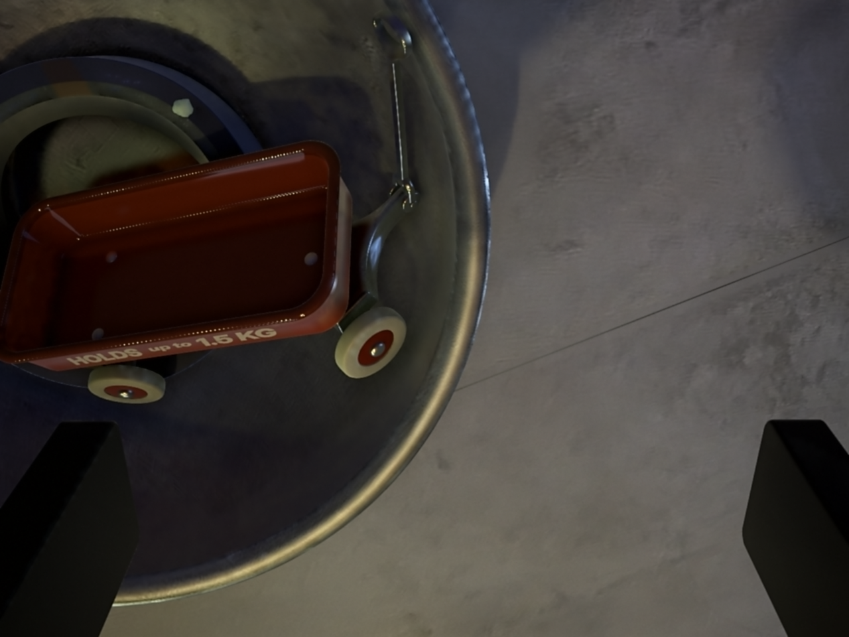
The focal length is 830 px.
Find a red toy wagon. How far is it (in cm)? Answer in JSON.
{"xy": [207, 241], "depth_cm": 23.0}
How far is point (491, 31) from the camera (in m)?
0.256
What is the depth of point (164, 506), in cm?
24.5
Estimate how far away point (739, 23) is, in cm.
25.9
